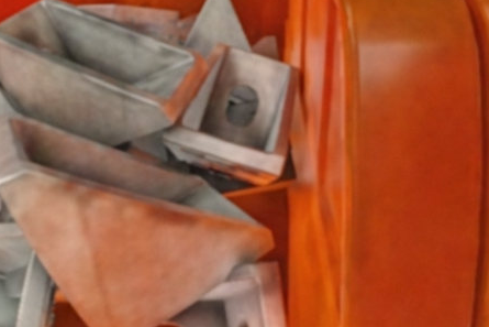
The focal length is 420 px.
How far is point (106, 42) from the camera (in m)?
0.074
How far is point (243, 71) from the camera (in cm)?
9.3
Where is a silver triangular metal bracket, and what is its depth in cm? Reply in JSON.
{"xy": [100, 67], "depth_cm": 7.7}
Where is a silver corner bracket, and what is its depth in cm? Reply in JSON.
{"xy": [264, 153], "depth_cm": 6.5}
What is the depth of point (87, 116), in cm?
6.2
